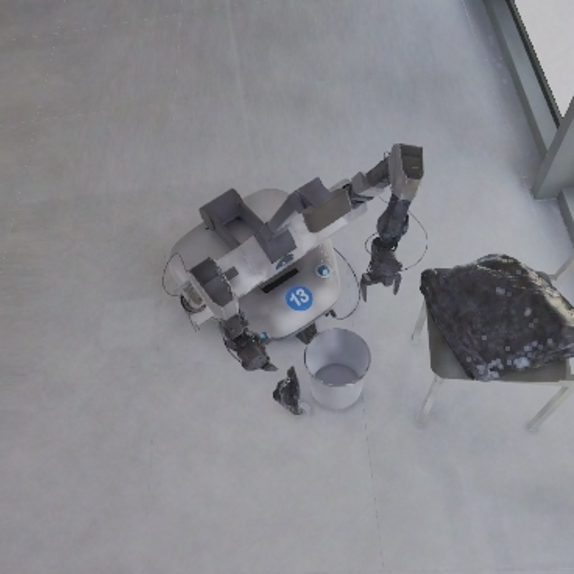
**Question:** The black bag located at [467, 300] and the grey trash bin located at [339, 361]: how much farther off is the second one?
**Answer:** 0.4 m.

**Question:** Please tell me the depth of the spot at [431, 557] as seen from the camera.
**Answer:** 1.7 m.

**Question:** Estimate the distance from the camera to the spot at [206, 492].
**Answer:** 1.9 m.

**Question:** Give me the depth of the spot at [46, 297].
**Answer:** 2.4 m.

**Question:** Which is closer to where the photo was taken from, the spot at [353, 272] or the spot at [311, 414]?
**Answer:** The spot at [311, 414].

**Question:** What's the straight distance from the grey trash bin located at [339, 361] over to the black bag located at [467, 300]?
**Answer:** 0.6 m.

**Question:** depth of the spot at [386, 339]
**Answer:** 2.2 m.

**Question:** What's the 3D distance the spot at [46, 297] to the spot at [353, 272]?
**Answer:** 1.4 m.

